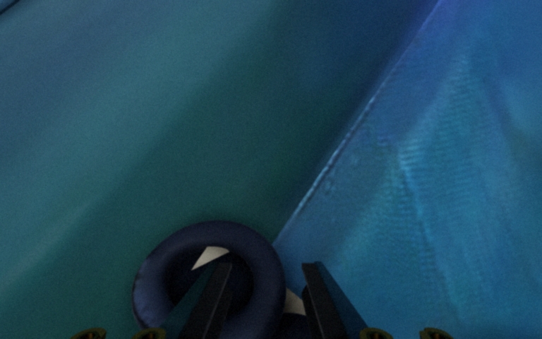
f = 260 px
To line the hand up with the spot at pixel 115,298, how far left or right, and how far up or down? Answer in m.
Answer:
left: 0.112 m, then down: 0.030 m
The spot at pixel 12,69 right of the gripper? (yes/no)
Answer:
no
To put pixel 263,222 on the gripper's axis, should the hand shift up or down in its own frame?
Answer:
up
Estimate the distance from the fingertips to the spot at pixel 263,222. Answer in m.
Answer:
approx. 0.056 m
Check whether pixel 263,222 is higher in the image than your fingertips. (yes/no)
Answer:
yes
